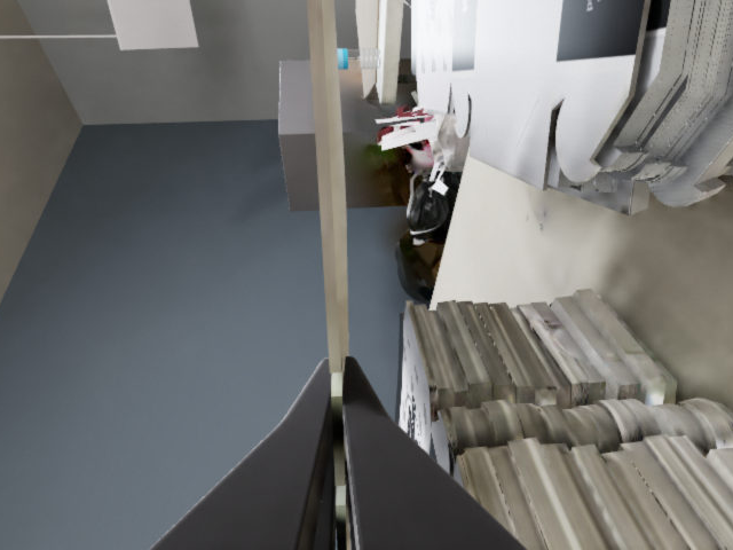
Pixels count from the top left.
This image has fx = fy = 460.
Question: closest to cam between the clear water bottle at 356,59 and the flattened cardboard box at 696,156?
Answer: It's the flattened cardboard box.

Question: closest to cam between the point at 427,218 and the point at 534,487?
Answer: It's the point at 534,487.

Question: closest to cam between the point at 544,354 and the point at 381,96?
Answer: It's the point at 544,354.

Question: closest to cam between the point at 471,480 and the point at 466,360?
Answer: It's the point at 471,480.

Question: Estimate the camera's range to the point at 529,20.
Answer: 20.2 cm from the camera.

